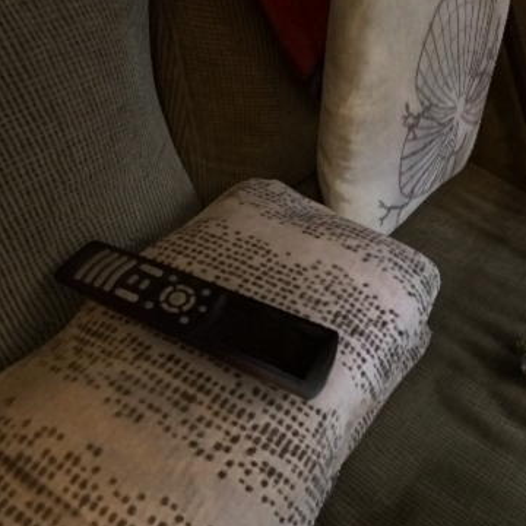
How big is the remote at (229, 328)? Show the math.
Physical size ≈ 22.8 cm
Edges: (64, 263), (331, 369)
Size in pixels = √((331 - 64)² + (369 - 263)²) = 287 px
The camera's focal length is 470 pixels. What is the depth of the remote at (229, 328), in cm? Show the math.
Distance = focal length × physical size / size in pixels = 470 × 22.8 / 287 = 37.3 cm
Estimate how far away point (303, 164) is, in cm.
68.0
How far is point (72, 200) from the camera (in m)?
0.375
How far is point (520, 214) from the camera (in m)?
0.803
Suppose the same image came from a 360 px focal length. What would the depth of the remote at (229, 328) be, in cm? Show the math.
Distance = focal length × physical size / size in pixels = 360 × 22.8 / 287 = 28.6 cm
